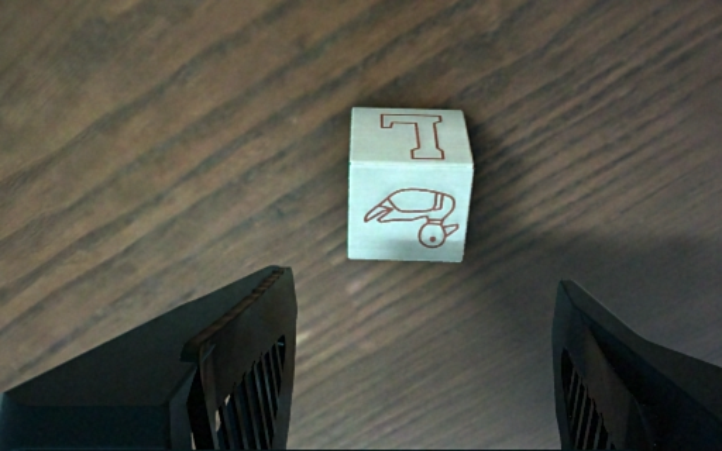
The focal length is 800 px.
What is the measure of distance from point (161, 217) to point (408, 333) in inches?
3.42

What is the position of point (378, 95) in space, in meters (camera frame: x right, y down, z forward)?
(0.005, -0.034, 0.209)

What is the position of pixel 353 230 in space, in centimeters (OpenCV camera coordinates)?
(-0.2, 0.1, 19.9)

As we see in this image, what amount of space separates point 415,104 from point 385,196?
0.032 metres

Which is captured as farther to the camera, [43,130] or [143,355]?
[43,130]

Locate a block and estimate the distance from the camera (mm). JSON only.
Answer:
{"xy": [396, 178], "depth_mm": 190}

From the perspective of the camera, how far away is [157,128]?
0.216 metres

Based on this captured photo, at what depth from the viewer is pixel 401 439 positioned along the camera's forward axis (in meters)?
0.290

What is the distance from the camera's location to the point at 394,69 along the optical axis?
0.673 ft

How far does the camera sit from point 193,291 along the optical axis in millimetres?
250

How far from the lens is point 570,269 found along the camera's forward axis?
24.3 centimetres

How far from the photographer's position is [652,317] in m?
0.254

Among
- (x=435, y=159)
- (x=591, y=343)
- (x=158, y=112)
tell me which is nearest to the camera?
(x=591, y=343)

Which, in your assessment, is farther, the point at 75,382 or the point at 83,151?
the point at 83,151

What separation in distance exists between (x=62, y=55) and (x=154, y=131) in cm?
3.0

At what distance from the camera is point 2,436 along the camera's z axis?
82 millimetres

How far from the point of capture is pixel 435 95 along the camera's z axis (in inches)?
8.24

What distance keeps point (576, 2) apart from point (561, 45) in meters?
0.011
